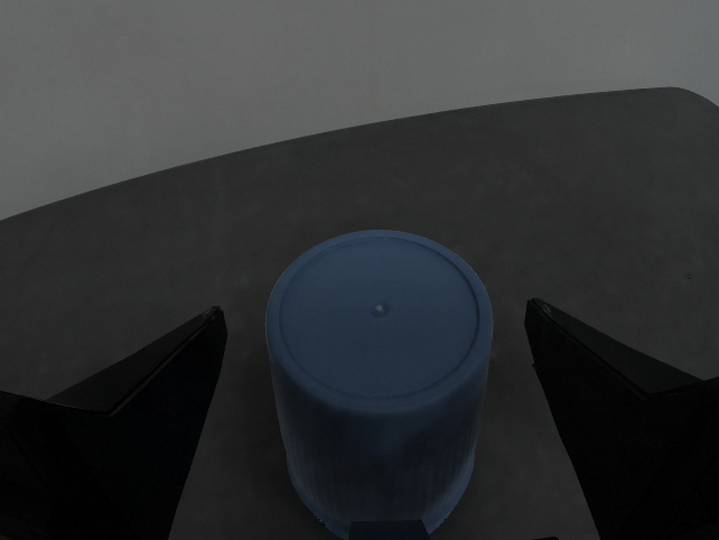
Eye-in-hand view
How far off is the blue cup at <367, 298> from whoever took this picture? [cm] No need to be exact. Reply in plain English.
Relative to the camera, the blue cup at <367, 298> sits at a depth of 11 cm.
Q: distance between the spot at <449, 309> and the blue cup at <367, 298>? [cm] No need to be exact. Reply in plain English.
The actual distance between the spot at <449, 309> and the blue cup at <367, 298> is close to 2 cm.
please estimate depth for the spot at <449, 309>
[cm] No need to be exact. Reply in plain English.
Looking through the camera, the spot at <449, 309> is about 11 cm away.
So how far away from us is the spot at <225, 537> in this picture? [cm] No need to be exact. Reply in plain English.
From the lens, the spot at <225, 537> is about 20 cm away.
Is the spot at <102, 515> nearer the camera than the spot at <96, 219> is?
yes
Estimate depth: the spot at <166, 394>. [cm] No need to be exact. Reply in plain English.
From the lens, the spot at <166, 394> is about 9 cm away.
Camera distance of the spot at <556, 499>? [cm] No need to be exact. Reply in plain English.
In camera coordinates, the spot at <556, 499> has a depth of 20 cm.
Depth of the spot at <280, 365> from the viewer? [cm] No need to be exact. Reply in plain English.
The distance from the camera to the spot at <280, 365> is 10 cm.
